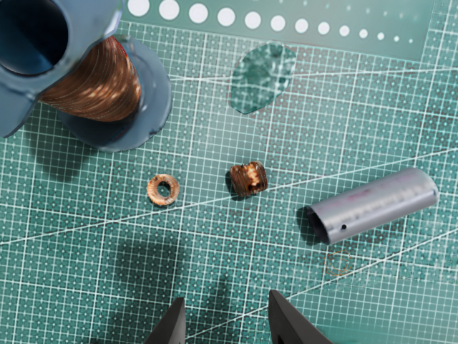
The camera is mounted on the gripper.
- need to line the fingers up with the copper coil at (169, 180), which way, left or right?
- left
- gripper axis vs the point at (229, 284): inside 1 inch?
- no
- Would the tool's pointing direction hit within 1 inch of the grey tube at (354, 208)?
- no
- Is the point at (307, 242) leftward or rightward of the gripper?
- right
- What planar move lines the claw up with the point at (381, 5), no forward motion? Round it. Spell it out.
- four inches to the right; five inches up
- Compute the distance along the gripper's forward axis from the finger tips to the grey tube at (354, 208). Round it. Spell it out.
- two inches
- After going 4 inches forward, am I still short of the copper coil at (169, 180)?
- no
- Find the depth of the point at (381, 5). Round it. Spell it out.
- six inches
